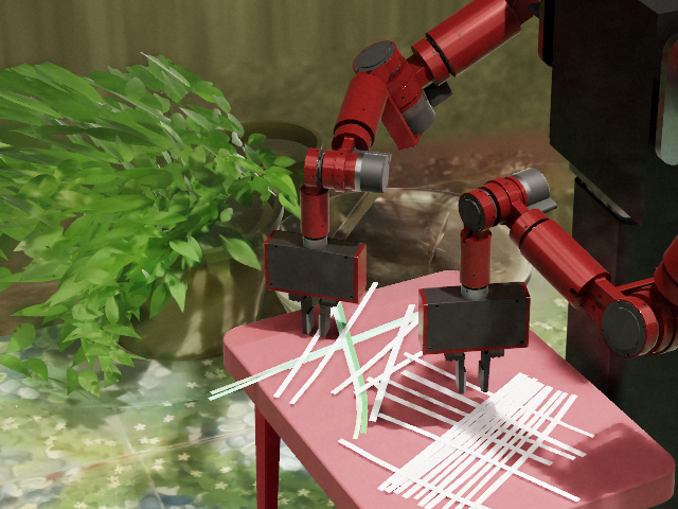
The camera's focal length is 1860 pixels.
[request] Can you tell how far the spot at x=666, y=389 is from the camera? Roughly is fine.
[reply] Roughly 2.8 metres
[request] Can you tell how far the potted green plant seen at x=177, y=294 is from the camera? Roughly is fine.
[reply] Roughly 3.4 metres
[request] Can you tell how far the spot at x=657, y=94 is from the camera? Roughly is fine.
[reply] Roughly 2.5 metres
